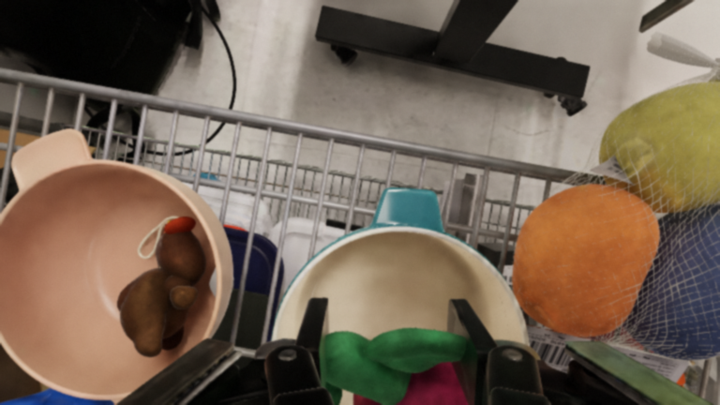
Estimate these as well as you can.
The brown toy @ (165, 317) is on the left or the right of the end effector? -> left
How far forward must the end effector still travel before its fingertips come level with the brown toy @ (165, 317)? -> 0.043 meters
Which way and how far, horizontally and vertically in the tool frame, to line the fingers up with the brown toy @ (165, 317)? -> left 0.108 meters, down 0.019 meters
